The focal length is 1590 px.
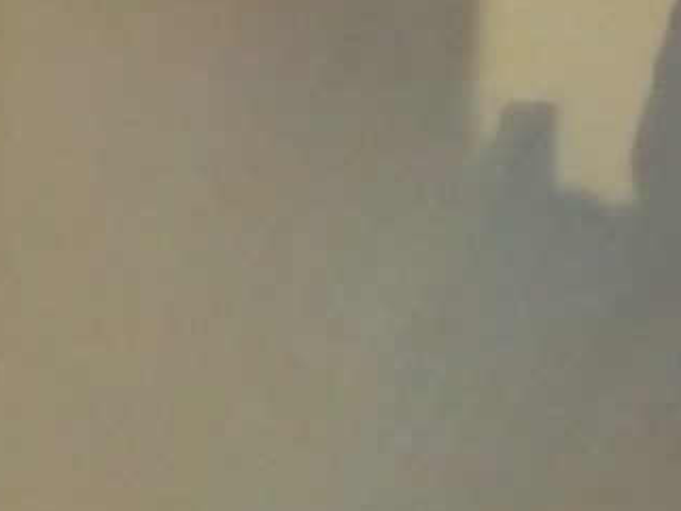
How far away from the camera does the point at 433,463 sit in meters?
0.273

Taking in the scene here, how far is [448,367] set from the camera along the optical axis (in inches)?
10.36

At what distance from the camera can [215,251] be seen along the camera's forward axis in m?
0.254

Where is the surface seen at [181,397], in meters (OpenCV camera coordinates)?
(-0.026, 0.023, 0.268)

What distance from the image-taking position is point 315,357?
0.263 meters

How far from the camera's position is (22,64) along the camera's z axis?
0.238 meters

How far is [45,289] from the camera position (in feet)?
0.847

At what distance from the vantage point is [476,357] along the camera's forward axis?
262 mm

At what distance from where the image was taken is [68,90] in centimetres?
24.0

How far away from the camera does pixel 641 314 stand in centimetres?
25.7
